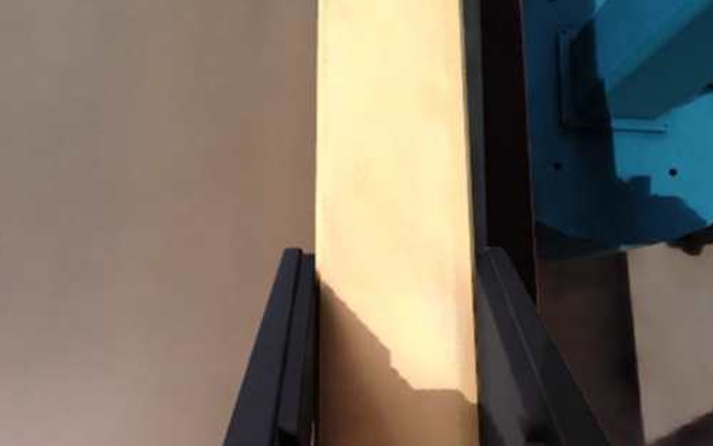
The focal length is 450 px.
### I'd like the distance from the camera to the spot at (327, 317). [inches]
3.6 inches.

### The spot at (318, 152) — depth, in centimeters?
9.8 centimeters.

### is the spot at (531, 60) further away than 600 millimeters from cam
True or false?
True.

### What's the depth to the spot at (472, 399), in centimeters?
8.9 centimeters.

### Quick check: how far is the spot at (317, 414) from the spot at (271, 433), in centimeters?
2.7 centimeters.

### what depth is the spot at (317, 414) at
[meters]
0.088 meters.

